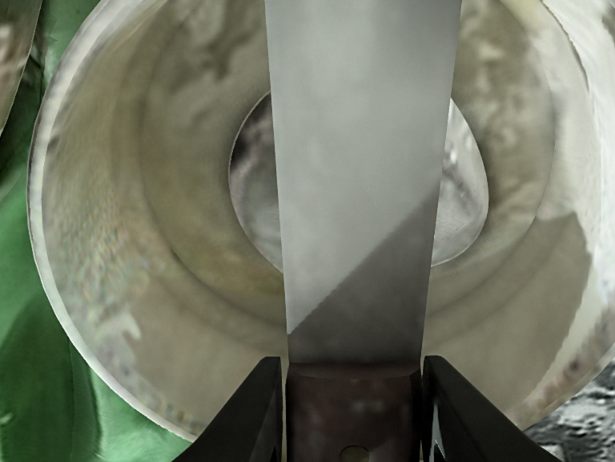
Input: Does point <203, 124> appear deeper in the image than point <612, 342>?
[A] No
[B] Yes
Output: [B]
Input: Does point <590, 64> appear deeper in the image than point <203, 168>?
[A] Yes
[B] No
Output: [B]
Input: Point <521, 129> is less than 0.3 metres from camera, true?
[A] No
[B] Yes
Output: [B]
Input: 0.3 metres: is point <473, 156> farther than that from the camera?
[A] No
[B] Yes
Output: [A]
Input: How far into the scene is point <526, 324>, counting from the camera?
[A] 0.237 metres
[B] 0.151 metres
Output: [B]
